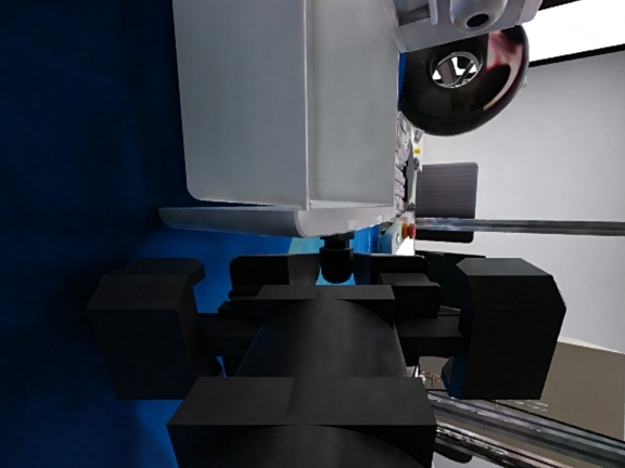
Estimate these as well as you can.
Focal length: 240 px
Along the optical axis, what's the offset from the spot at pixel 342,345 to the spot at pixel 77,57?
[A] 8.9 cm
[B] 3.7 cm
[C] 5.7 cm
[D] 2.4 cm
C
Along the optical axis, what's the offset from the spot at pixel 531,316 to the spot at pixel 209,125?
[A] 5.6 cm
[B] 3.7 cm
A
Looking at this photo, what's the depth of the spot at pixel 54,242?
[A] 11.7 cm
[B] 24.8 cm
A
Guess how far the spot at pixel 13,27 is from the lens.
[A] 19.5 cm
[B] 10.7 cm
B
What distance separates the spot at pixel 531,316 from the spot at pixel 209,125?
[A] 16.5 cm
[B] 7.0 cm
[C] 10.7 cm
A
Estimate how far from the lens the spot at pixel 75,311 is.
[A] 25.8 cm
[B] 12.5 cm
B
Say how far the spot at pixel 77,57 is from the spot at pixel 54,242.
[A] 4.4 cm
[B] 7.7 cm
B
